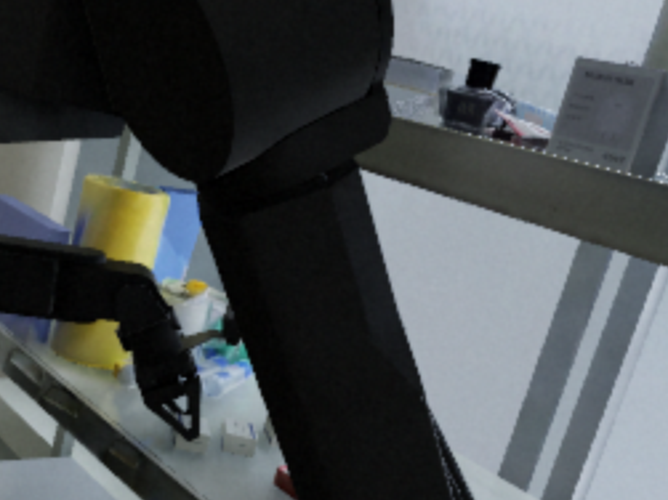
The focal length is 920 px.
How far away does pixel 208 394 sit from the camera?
124.8cm

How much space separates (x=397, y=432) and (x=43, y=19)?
287 mm

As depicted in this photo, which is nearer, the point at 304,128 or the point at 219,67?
the point at 219,67

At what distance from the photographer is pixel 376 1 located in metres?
0.446

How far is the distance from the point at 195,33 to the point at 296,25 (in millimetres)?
46

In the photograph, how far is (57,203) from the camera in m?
2.461

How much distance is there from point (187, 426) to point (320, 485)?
1.860 ft

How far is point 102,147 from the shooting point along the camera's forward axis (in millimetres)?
2381

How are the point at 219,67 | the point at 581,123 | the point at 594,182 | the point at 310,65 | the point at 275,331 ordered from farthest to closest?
the point at 581,123 → the point at 594,182 → the point at 275,331 → the point at 310,65 → the point at 219,67

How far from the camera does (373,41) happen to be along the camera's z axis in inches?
17.75

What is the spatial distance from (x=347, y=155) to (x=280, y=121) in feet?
0.159

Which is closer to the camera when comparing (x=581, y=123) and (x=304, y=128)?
(x=304, y=128)

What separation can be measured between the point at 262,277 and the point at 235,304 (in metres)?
0.030

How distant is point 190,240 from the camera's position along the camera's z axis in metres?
1.458

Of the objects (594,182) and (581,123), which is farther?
(581,123)

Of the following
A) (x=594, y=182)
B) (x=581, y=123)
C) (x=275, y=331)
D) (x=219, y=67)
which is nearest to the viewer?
(x=219, y=67)

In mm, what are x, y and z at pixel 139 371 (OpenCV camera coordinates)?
(-217, 135, 1007)

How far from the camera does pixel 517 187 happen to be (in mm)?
708

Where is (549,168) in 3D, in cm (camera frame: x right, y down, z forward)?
(15.3, -5.7, 69.1)

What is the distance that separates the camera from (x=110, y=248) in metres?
1.200

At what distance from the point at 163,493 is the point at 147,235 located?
381 millimetres

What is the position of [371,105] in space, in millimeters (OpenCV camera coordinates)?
(18, -72, 476)

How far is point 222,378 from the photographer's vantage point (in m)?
1.252
